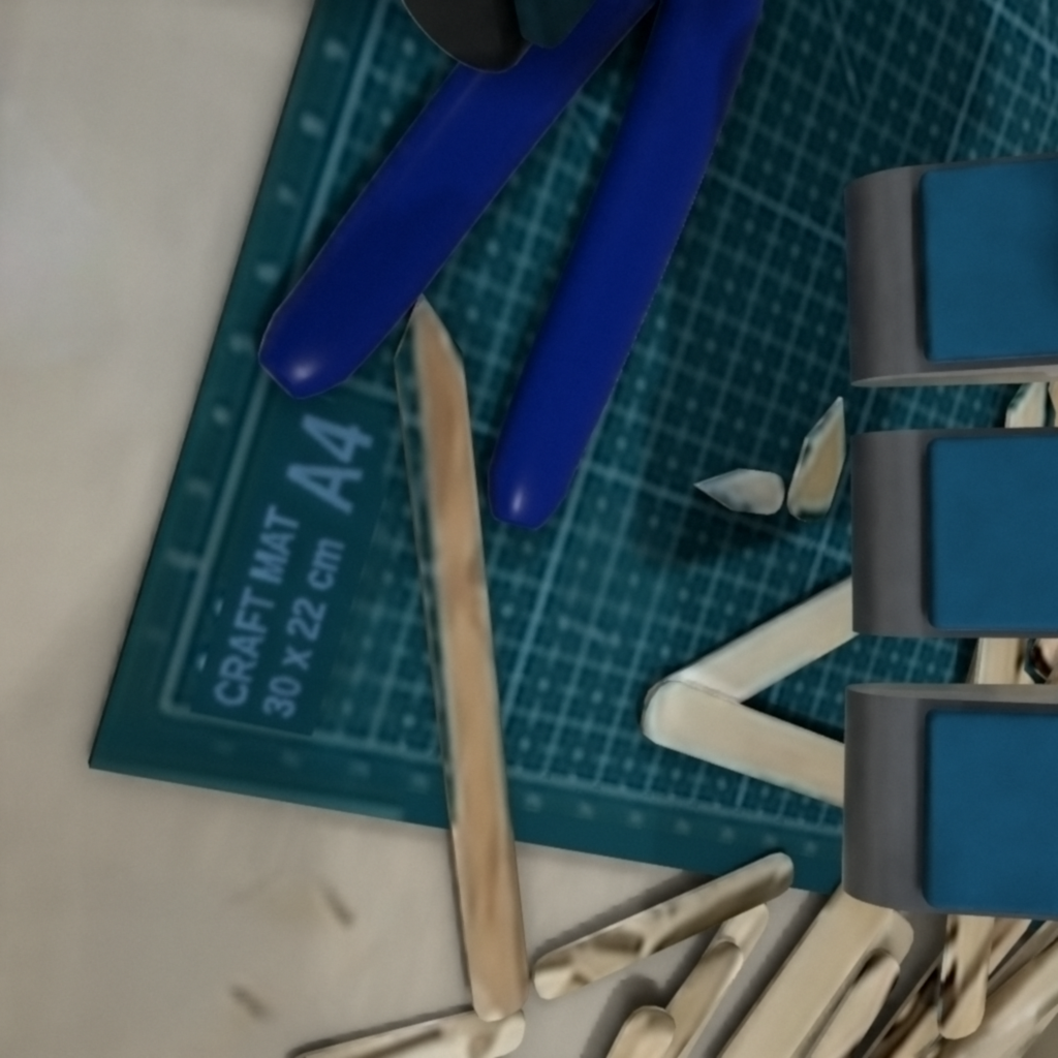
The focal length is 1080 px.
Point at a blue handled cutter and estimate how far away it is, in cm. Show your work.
Pixel: (567, 335)
Edge pixels: (575, 239), (663, 272)
Apparent span = sqrt((663 - 575)^2 + (272 - 239)^2) = 94 px
Actual span ≈ 1.4 cm
Depth = focal length * actual span / apparent span = 1080 * 1.4 / 94 = 16.1 cm
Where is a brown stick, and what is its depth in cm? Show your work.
Pixel: (457, 682)
Edge pixels: (429, 660), (493, 653)
Apparent span = sqrt((493 - 429)^2 + (660 - 653)^2) = 64 px
Actual span ≈ 1.0 cm
Depth = focal length * actual span / apparent span = 1080 * 1.0 / 64 = 16.9 cm
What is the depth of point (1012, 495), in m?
0.122
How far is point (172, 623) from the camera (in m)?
0.144
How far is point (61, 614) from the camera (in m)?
0.140
